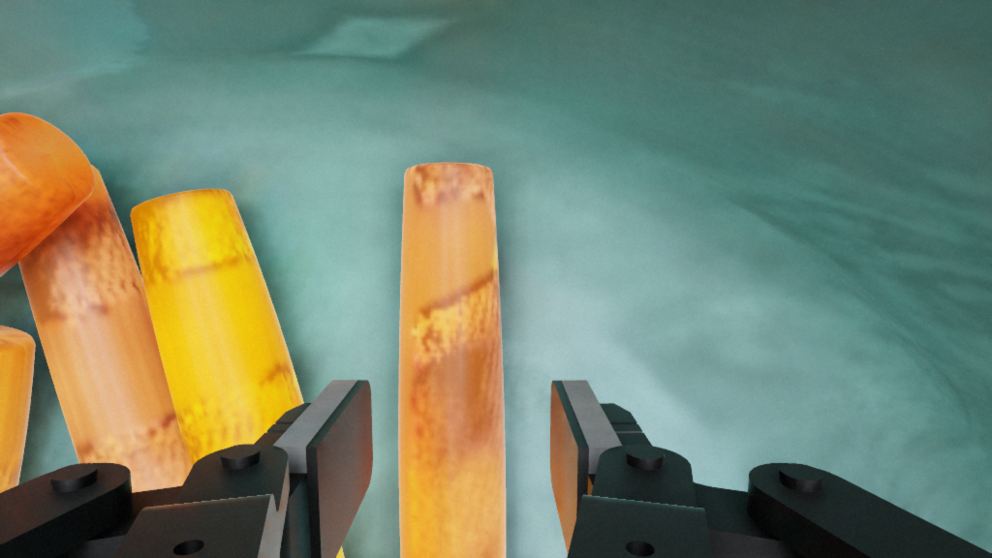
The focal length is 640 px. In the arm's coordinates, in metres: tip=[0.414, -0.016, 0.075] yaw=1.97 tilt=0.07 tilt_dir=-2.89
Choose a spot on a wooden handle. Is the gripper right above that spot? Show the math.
Wooden handle: pixel (455, 493)
Where the gripper would land: (464, 400)
Gap right in the picture ≈ -0.003 m
Gap up in the picture ≈ -0.022 m
Picture right, in the arm's axes = (cos(yaw), sin(yaw)) = (cos(1.97), sin(1.97)) = (-0.389, 0.921)
Picture up, in the arm's axes = (-sin(yaw), cos(yaw)) = (-0.921, -0.389)
Move = gap right · picture right + gap up · picture up = -0.003 · (-0.389, 0.921) + (-0.022) · (-0.921, -0.389) = (0.021, 0.006) m
New position = tip + move = (0.414, -0.016) + (0.021, 0.006) = (0.435, -0.010) m
Length of the move = √(0.021² + 0.006²) = 0.022 m
Lined up (within 0.02 m)? 0.022 ≥ 0.02, so no
